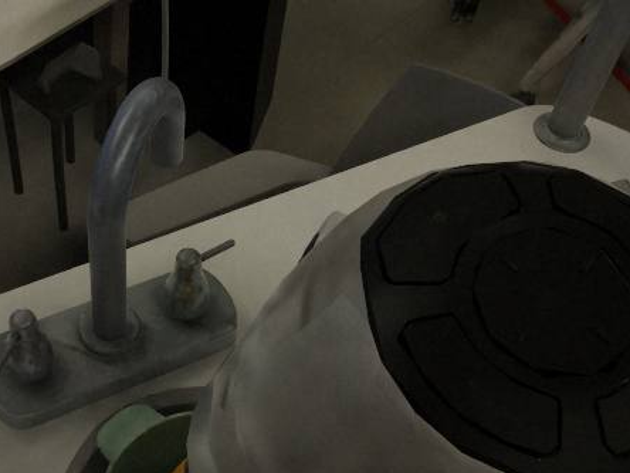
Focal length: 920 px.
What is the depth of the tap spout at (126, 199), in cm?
49.7
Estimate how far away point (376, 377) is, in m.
0.169
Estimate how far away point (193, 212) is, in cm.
95.1
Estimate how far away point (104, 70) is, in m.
1.587
